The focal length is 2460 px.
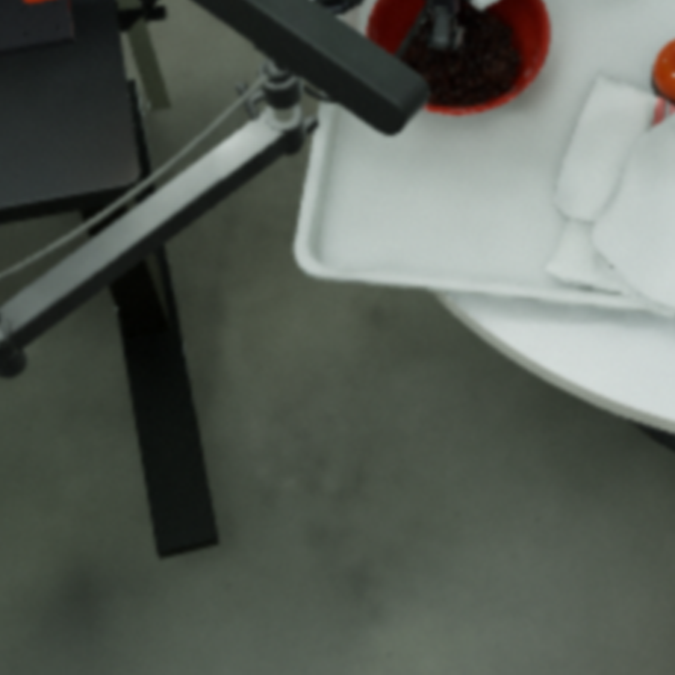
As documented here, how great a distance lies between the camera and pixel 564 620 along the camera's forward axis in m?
2.75

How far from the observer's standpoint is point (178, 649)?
9.092 feet

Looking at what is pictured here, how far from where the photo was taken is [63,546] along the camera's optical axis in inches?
111.57

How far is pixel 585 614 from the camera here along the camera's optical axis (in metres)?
2.75

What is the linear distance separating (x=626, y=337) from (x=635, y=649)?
72.7 centimetres

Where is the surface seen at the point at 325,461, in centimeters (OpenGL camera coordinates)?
(-1.4, -14.3, -285.1)

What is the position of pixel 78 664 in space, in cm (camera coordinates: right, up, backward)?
(-29.1, -36.7, -277.4)

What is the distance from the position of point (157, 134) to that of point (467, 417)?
543 millimetres

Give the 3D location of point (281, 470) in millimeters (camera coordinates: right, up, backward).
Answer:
(-65, -154, -2851)

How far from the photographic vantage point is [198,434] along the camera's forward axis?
280.8cm

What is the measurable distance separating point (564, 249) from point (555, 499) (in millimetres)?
735

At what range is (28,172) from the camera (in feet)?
6.58

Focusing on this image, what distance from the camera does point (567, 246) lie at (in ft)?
6.97

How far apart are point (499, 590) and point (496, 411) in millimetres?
219

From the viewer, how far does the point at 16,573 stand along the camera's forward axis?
282.5cm

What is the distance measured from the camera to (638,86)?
218.7 cm

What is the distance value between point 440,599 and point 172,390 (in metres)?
0.39
